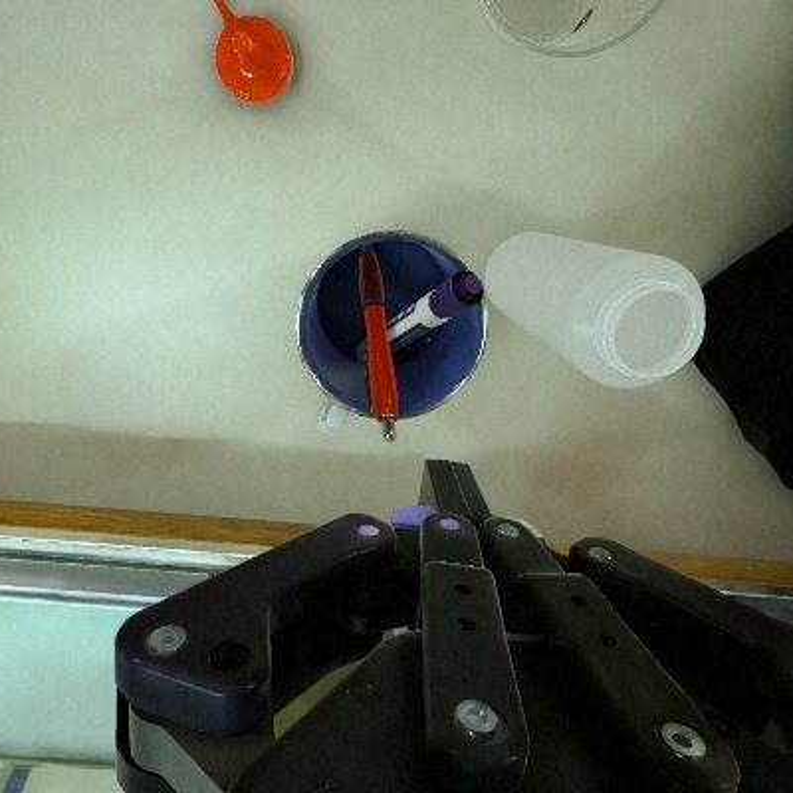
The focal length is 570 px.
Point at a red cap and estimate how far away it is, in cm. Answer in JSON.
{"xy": [242, 46], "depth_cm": 27.7}
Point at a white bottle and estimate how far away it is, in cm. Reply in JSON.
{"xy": [603, 292], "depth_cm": 21.7}
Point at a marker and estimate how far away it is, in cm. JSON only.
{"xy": [413, 320], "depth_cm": 30.2}
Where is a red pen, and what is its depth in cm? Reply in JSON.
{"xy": [373, 310], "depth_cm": 32.3}
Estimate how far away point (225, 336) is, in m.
0.38
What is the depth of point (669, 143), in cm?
34.2
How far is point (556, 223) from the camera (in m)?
0.36
